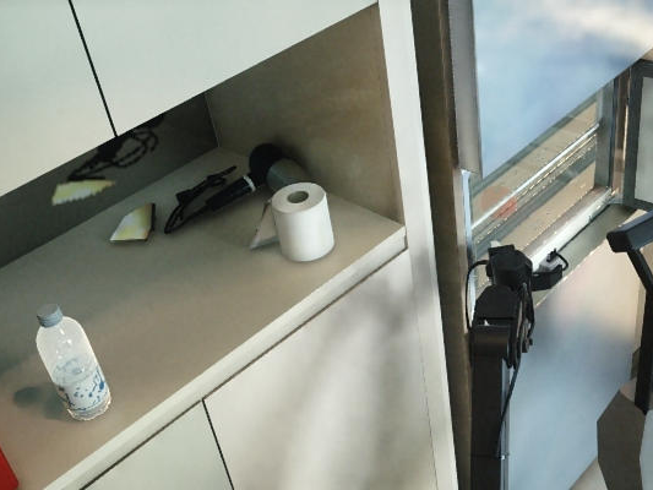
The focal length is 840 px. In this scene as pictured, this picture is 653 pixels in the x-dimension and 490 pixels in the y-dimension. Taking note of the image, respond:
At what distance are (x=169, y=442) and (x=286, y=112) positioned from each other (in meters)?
0.636

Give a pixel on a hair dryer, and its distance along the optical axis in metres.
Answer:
(266, 172), 1.549 metres

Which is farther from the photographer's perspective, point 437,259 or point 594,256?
point 594,256

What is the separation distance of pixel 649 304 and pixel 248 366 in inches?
23.10

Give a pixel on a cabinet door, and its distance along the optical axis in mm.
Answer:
(358, 402), 1526 mm

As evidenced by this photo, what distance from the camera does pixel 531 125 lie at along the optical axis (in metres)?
1.443

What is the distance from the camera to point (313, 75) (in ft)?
4.648

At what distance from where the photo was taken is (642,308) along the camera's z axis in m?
2.414

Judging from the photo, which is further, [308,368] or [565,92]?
[565,92]

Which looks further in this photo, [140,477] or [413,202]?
[413,202]

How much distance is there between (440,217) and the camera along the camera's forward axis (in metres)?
1.527

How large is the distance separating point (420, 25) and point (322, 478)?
818mm

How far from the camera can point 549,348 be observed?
5.957 ft

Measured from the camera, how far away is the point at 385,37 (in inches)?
49.06

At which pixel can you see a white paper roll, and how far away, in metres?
(304,211), 1.346 metres

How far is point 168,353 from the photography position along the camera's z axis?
1.270 m

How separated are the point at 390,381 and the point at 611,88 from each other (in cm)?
78.2

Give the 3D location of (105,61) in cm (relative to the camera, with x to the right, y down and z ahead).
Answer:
(-24.9, -20.7, 94.3)

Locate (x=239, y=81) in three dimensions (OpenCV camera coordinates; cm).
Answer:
(-16.6, -31.2, 159.7)

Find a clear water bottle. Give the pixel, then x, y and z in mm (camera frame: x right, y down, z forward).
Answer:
(81, 376), at (-332, 179, 1132)

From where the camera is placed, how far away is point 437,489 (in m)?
1.860
